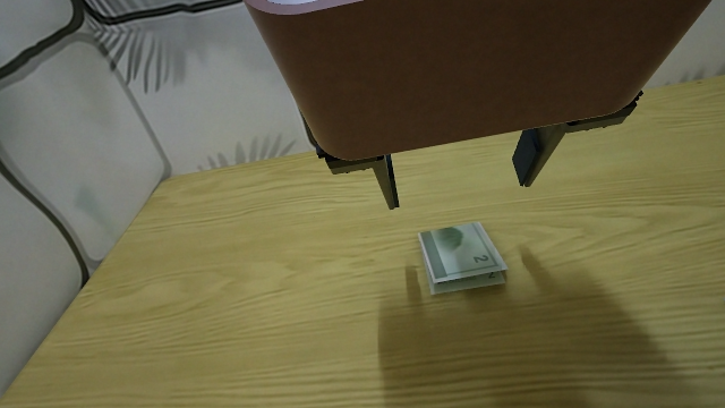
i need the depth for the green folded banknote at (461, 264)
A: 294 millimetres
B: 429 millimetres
A
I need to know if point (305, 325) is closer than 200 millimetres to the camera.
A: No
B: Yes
A
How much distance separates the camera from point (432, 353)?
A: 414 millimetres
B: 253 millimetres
B
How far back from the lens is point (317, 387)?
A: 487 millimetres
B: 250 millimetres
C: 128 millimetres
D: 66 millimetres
B
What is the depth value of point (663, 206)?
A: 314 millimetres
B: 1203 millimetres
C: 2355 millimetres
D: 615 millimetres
A
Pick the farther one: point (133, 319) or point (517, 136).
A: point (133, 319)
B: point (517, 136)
B
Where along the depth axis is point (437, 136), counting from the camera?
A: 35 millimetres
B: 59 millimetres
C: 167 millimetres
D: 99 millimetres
C
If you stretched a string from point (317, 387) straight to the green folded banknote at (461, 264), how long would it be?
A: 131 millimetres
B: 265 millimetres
A
